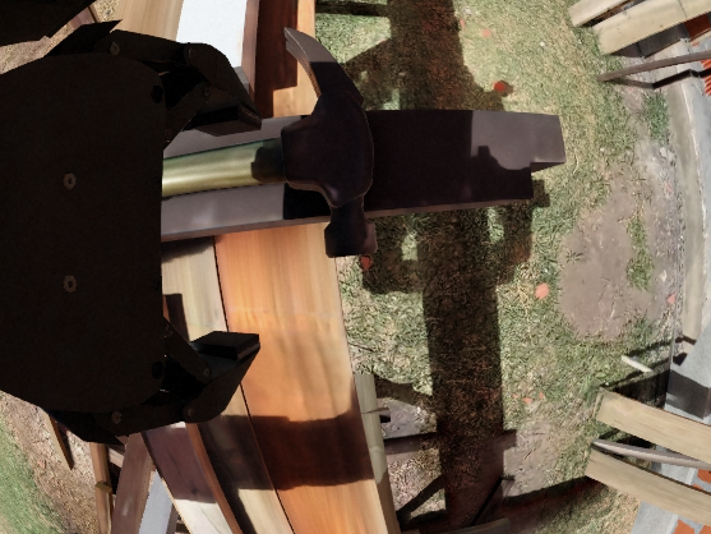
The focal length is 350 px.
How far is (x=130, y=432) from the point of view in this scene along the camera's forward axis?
0.245ft

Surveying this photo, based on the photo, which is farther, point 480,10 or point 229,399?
point 480,10

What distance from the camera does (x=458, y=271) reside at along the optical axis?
99.1 centimetres

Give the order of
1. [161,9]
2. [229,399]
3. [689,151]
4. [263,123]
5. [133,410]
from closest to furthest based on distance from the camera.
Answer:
[133,410] < [229,399] < [263,123] < [161,9] < [689,151]

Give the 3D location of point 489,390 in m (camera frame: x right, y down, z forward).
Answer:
(0.424, 0.410, 1.026)

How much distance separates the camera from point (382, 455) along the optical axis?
738 millimetres

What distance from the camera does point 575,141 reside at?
3.278 feet

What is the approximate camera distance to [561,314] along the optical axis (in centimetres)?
102.4

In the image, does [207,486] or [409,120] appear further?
[207,486]

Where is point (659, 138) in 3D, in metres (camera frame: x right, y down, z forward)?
(1.279, -0.537, 0.995)

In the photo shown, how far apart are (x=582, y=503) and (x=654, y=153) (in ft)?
5.385

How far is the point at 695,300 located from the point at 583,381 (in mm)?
647

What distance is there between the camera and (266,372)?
0.278m

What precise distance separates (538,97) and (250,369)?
3.931ft

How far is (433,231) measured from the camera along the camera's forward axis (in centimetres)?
97.5

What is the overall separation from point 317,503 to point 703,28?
1903mm

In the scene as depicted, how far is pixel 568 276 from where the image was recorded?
1014mm
